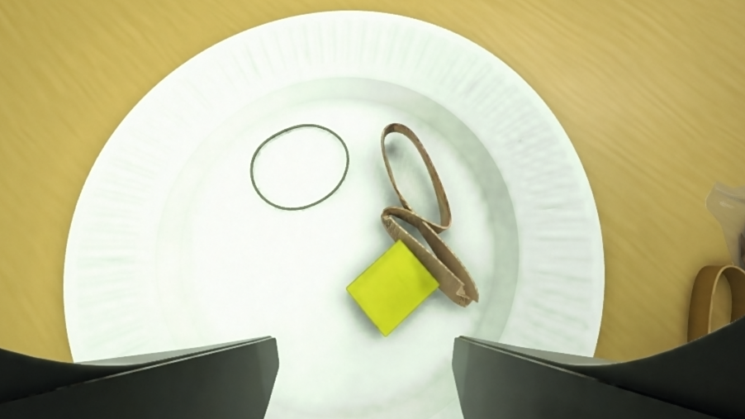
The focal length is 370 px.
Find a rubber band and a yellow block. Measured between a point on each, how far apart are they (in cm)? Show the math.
Rubber band: at (446, 272), depth ≈ 15.7 cm
Yellow block: at (402, 292), depth ≈ 15.7 cm
Gap in the image plane ≈ 2.1 cm
Depth gap = 15.7 - 15.7 = 0.0 cm
Straight-line distance = √(gap in the image plane² + depth gap²) = √(2.1² + 0.0²) = 2.1 cm
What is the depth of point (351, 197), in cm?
18.0
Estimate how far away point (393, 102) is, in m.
0.188
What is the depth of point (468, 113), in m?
0.176
